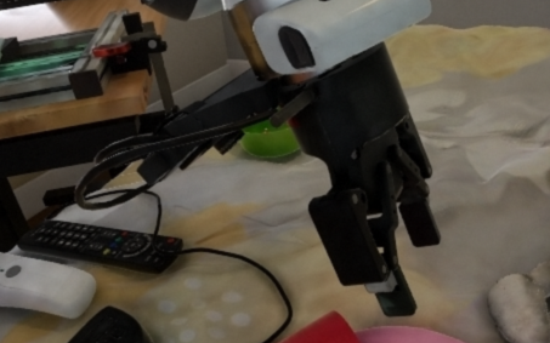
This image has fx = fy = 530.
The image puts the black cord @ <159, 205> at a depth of 25 in.
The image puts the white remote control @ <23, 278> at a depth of 20 in.
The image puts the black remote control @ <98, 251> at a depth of 23 in.
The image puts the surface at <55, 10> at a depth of 56 in.
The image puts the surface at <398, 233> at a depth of 22 in.
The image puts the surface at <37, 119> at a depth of 30 in.
